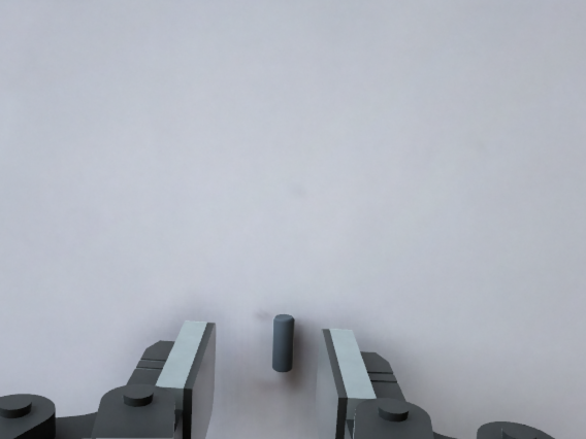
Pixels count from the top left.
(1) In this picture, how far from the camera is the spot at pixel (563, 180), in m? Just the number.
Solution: 0.157
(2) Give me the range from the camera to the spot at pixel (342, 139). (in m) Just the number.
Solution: 0.154
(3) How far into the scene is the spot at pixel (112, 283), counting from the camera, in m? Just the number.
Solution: 0.161
